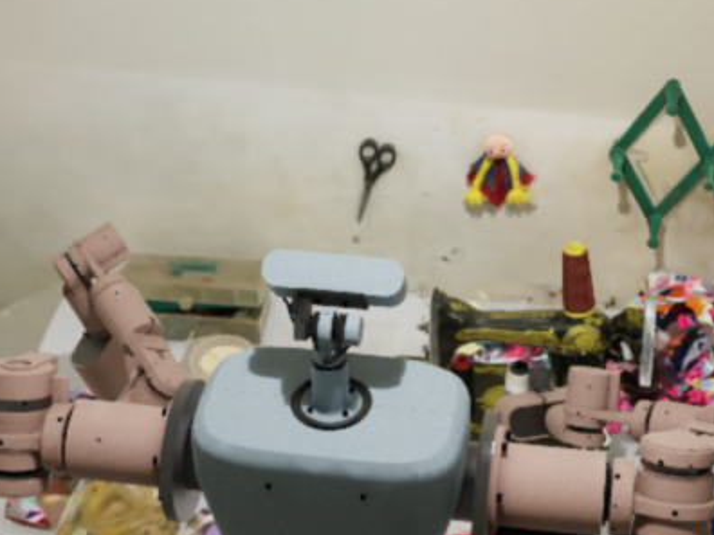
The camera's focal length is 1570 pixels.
Guess how far the black sewing machine at <590, 344> is from the lens. No need to be exact. Answer in a sentence. The black sewing machine at <590, 344> appears at a camera distance of 8 feet.
What distance is pixel <491, 534> from the camera at? No need to be exact. Answer in a sentence. From the look of it, pixel <491, 534> is 6 feet from the camera.
Estimate depth: pixel <622, 359>. No need to be exact. Answer in a sentence. The camera is separated from pixel <622, 359> by 8 feet.
does pixel <422, 519> sit further than 10 feet away from the lens
Return a boolean. false
What's the z-distance of pixel <630, 126> from the camera? No need to be exact. Answer in a sentence. The z-distance from the camera to pixel <630, 126> is 9 feet.
Checking: how far is pixel <549, 330> from my camera right now? No need to be exact. Answer in a sentence. The distance between the lens and pixel <549, 330> is 8 feet.
Using depth, how far is pixel <574, 251> from pixel <422, 519>? No need to be exact. Answer in a sentence. A straight line from pixel <574, 251> to pixel <422, 519> would be 3 feet long.
